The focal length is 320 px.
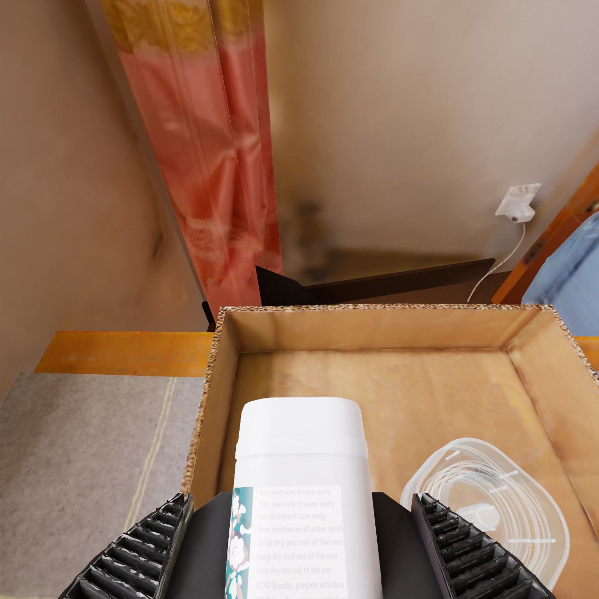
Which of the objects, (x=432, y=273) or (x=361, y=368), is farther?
(x=432, y=273)

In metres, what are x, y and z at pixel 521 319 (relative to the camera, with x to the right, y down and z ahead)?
(0.173, 0.016, 0.246)

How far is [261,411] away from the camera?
96 mm

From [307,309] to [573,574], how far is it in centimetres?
22.2

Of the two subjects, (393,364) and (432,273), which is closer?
(393,364)

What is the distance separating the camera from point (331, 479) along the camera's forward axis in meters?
0.09

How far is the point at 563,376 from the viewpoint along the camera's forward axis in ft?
0.73

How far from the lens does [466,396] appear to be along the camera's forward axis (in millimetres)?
252

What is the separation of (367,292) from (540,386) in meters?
0.78

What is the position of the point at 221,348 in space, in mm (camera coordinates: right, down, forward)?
(-55, 34, 222)

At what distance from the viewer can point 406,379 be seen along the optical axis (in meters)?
0.26

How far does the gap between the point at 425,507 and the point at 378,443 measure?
0.454 feet

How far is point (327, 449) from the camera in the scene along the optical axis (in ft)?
0.29

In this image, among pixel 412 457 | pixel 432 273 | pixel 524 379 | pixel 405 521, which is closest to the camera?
pixel 405 521

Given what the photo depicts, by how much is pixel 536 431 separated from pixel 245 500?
0.24m

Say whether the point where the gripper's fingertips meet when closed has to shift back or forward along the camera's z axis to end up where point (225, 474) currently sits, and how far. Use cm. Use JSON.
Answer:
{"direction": "forward", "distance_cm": 10.1}

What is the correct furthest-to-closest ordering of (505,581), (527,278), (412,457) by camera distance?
(527,278)
(412,457)
(505,581)

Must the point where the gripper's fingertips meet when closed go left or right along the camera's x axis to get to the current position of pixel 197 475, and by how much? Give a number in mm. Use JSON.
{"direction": "left", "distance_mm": 57}

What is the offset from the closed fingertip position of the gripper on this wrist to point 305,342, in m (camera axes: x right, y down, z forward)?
(0.004, -0.035, 0.152)

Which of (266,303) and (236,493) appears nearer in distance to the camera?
(236,493)

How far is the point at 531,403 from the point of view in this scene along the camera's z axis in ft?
0.81

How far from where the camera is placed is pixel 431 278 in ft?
3.37

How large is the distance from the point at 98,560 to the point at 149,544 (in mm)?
12

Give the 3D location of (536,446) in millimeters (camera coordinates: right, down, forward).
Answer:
(170, 105, 227)

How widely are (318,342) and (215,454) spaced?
114mm

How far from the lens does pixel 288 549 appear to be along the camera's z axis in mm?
78

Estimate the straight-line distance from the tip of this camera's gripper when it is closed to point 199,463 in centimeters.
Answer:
8.6
